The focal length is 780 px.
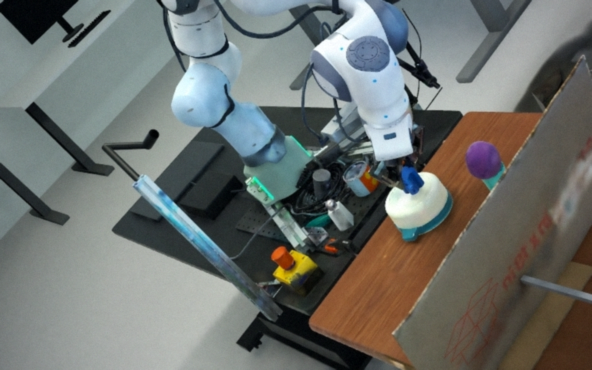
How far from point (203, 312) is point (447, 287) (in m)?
2.24

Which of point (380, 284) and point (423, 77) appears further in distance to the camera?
point (423, 77)

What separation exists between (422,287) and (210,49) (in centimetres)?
69.7

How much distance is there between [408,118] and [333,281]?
48.7 centimetres

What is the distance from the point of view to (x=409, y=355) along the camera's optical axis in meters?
1.16

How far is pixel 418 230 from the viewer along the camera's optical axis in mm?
1509

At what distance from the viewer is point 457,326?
1.22 metres

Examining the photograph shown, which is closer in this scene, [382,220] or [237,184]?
[382,220]

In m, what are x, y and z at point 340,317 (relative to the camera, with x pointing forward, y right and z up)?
(1.489, 0.084, -0.252)

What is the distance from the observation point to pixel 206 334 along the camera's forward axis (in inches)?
125.05

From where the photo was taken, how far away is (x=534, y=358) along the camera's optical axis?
4.253 feet

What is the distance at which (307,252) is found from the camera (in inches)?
69.76

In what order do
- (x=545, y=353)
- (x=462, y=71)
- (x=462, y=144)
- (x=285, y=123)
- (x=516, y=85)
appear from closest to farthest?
(x=545, y=353) → (x=462, y=144) → (x=285, y=123) → (x=516, y=85) → (x=462, y=71)

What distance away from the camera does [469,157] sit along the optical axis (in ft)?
4.58

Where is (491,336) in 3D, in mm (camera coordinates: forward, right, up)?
(1297, 324, -251)

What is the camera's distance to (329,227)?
1801 millimetres

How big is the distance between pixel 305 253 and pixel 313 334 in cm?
78.7
